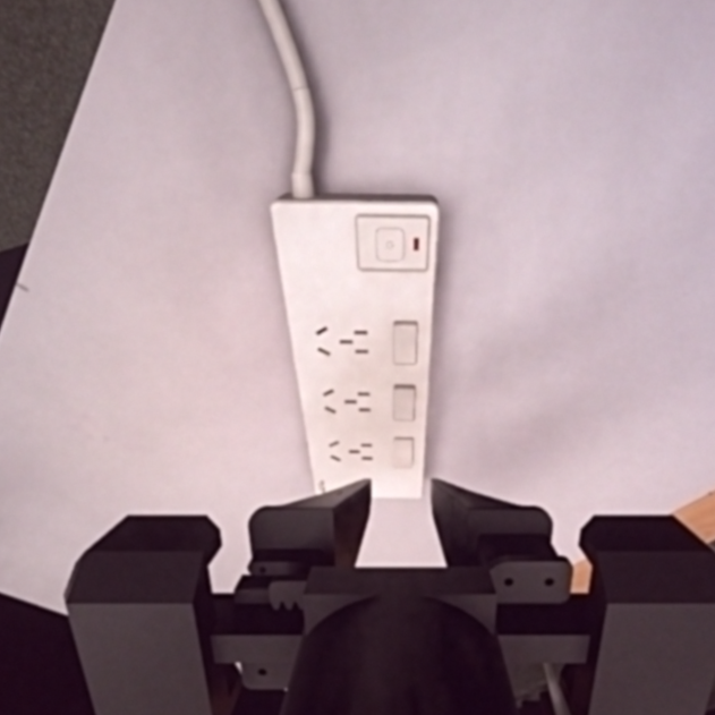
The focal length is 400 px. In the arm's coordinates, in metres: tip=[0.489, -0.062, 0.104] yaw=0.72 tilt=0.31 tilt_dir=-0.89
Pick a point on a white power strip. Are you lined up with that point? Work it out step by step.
White power strip: at (385, 317)
Where the gripper would land: (402, 405)
Gap right in the image ~ -0.010 m
Gap up in the image ~ 0.062 m
Image right, in the arm's axes = (cos(yaw), sin(yaw)) = (cos(0.72), sin(0.72)) = (0.752, 0.659)
Image up, in the arm's axes = (-sin(yaw), cos(yaw)) = (-0.659, 0.752)
Move = gap right * image right + gap up * image up = -0.010 * (0.752, 0.659) + 0.062 * (-0.659, 0.752) = (-0.048, 0.040) m
Target = tip + move = (0.489, -0.062) + (-0.048, 0.040) = (0.441, -0.022) m
Distance to move = sqrt((-0.048)**2 + 0.040**2) = 0.062 m
Lined up (within 0.02 m)? 0.062 >= 0.02, so no
